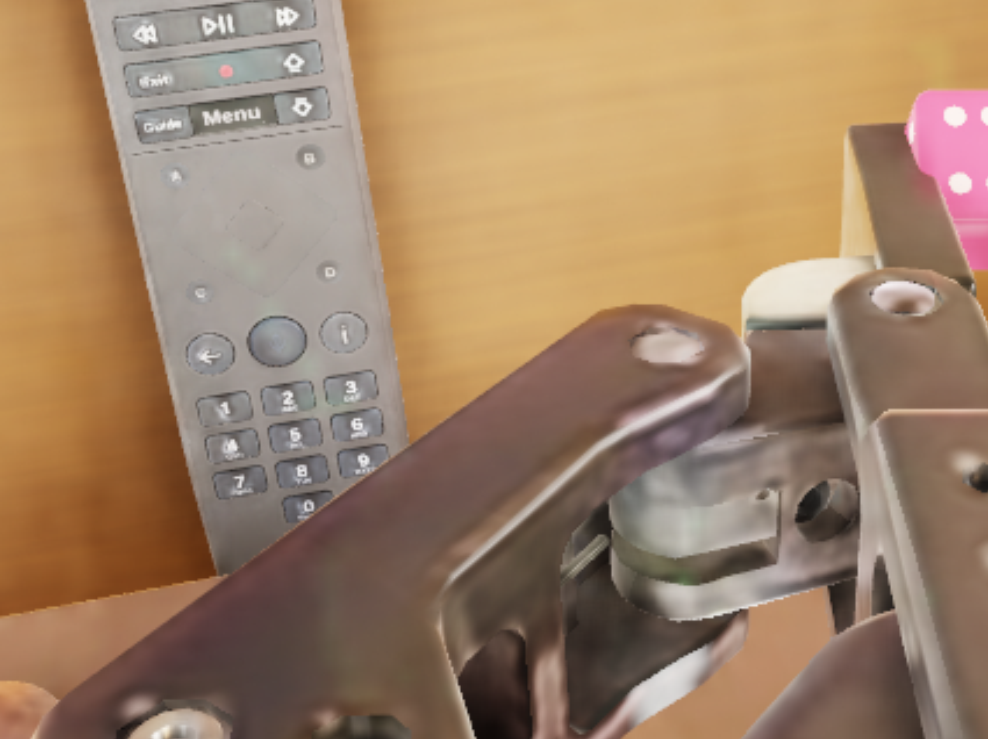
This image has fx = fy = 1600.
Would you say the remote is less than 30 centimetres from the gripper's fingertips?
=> yes
